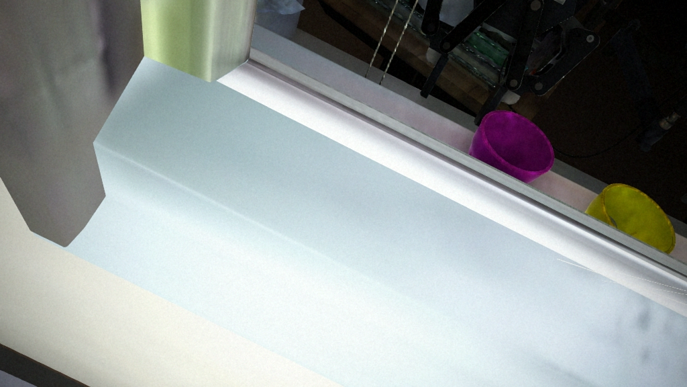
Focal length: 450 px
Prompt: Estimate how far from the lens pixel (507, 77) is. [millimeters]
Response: roughly 361 millimeters

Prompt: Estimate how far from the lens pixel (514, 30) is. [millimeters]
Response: roughly 350 millimeters

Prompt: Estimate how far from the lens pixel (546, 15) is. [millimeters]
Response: roughly 341 millimeters

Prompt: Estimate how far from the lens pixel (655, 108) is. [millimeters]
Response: roughly 687 millimeters

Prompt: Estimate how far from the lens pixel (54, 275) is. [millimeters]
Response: roughly 498 millimeters

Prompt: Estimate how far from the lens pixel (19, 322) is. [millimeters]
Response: roughly 809 millimeters

